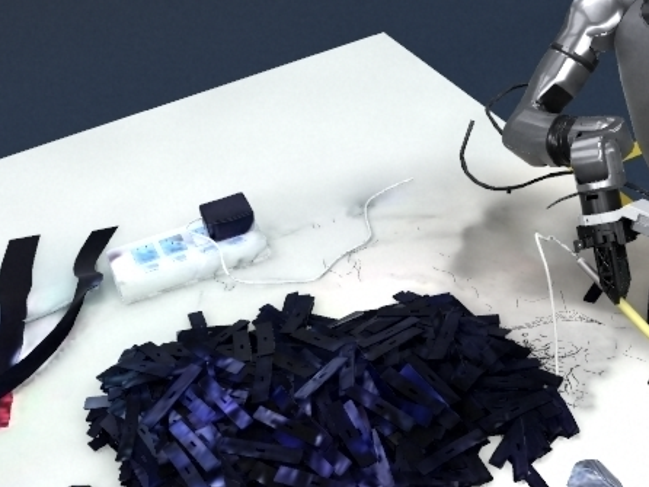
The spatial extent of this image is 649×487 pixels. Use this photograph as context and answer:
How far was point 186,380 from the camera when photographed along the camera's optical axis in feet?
5.144

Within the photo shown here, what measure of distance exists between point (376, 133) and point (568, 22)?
1.699ft

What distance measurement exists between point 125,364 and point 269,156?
1.973ft

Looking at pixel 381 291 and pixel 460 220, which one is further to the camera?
pixel 460 220

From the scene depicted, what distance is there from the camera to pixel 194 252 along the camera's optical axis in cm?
186.7

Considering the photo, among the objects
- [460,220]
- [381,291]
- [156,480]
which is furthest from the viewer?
[460,220]

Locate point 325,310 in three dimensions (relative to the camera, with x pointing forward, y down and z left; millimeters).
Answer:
(1759, 91, -1)

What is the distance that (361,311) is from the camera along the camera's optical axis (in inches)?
68.22

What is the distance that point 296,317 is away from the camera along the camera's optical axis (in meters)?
1.732

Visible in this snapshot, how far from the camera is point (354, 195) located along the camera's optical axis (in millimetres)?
1991

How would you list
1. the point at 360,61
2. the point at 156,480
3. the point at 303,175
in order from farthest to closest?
the point at 360,61 → the point at 303,175 → the point at 156,480

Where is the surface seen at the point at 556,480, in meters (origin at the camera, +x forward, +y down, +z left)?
(1.431, 0.263, -0.257)

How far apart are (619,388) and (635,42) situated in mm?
447

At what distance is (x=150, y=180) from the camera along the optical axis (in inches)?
83.72

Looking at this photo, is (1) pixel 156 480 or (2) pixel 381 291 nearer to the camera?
(1) pixel 156 480

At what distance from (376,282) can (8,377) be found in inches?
20.12

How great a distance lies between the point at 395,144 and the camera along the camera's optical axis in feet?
6.892

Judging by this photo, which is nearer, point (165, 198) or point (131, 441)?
point (131, 441)

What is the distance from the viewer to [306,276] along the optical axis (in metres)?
1.831

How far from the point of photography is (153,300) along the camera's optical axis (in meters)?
1.843

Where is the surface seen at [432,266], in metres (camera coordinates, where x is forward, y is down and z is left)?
(1.801, 0.033, -0.151)

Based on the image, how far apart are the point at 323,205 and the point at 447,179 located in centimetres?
19.5

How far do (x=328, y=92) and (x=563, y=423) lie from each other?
96.7 centimetres
